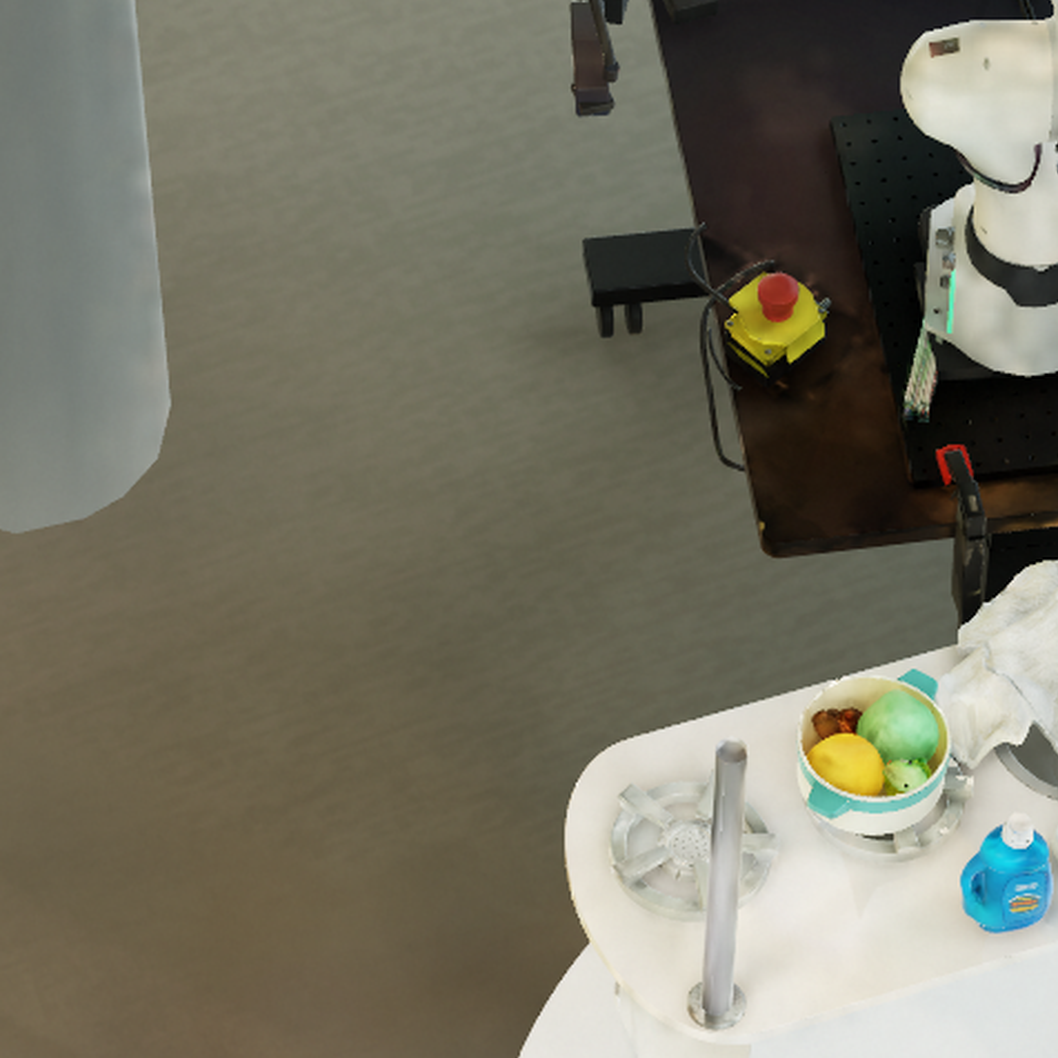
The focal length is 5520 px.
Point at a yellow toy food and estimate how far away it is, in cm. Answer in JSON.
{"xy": [836, 765], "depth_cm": 441.4}
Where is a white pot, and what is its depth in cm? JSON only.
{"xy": [856, 812], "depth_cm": 441.7}
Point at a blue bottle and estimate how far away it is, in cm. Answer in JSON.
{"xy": [994, 903], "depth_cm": 438.3}
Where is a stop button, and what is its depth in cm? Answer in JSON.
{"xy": [787, 305], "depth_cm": 515.2}
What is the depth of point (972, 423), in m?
5.153
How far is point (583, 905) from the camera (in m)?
4.435
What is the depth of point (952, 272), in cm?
512.8
